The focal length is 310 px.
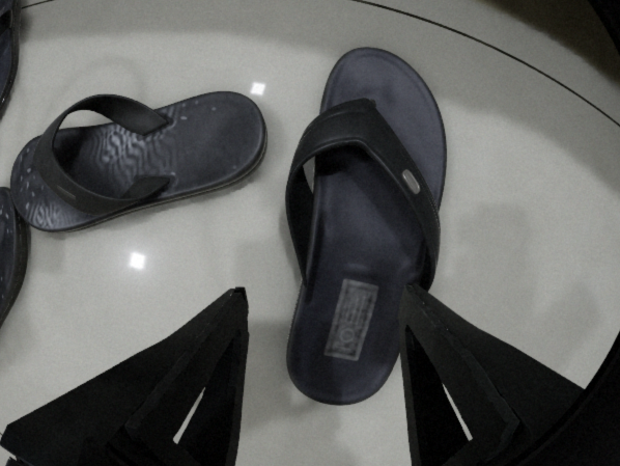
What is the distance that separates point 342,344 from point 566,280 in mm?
241

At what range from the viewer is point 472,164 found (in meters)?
0.241

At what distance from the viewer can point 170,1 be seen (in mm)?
241

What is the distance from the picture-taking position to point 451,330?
63 mm

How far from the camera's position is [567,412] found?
0.032 ft

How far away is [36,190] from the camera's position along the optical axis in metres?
0.211

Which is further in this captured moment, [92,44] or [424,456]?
[92,44]

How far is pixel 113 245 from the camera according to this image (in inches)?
8.97

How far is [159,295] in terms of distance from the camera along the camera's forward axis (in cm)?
22.7

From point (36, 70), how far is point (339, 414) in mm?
491

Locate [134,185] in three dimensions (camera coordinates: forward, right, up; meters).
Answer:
(0.212, -0.135, 0.036)

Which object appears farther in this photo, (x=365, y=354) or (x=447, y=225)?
(x=447, y=225)

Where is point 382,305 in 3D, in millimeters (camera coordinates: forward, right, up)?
(214, 51, -52)

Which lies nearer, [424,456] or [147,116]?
[424,456]

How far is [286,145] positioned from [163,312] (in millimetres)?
166

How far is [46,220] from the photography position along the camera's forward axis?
8.22 inches

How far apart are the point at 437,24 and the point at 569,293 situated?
0.306 metres
